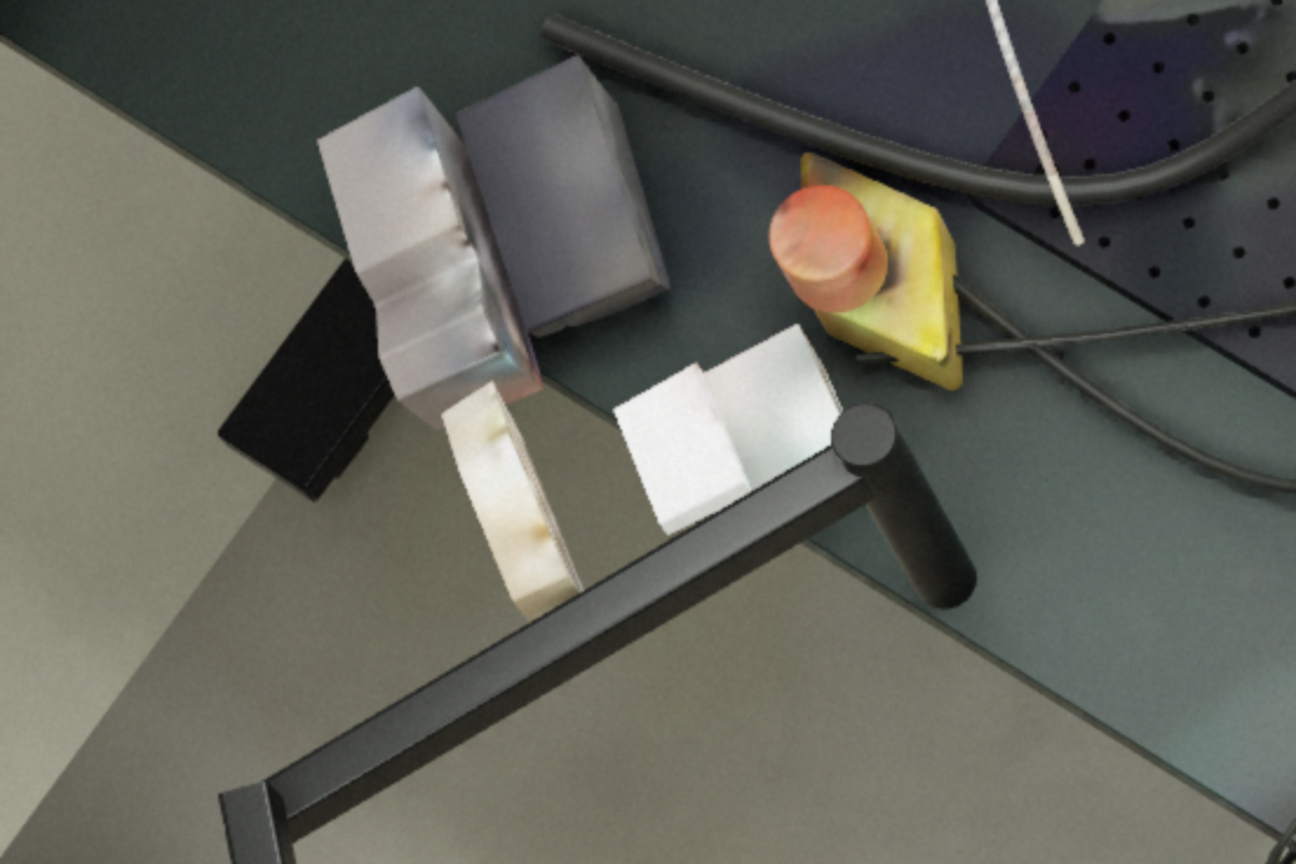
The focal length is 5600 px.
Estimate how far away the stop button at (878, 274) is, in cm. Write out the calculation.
Actual size ≈ 6.5 cm
Edges: (848, 342), (913, 199)
Apparent size = √((913 - 848)² + (342 - 199)²) = 157 px
Distance = focal length · actual size / apparent size = 5600 · 6.5 / 157 = 231.8 cm
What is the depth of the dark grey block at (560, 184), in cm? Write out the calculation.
Actual size ≈ 10.2 cm
Edges: (527, 79), (603, 316)
Apparent size = √((603 - 527)² + (316 - 79)²) = 249 px
Distance = focal length · actual size / apparent size = 5600 · 10.2 / 249 = 229.4 cm
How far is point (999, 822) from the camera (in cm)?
316.6
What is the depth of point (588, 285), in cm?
230.2
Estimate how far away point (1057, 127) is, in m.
2.336
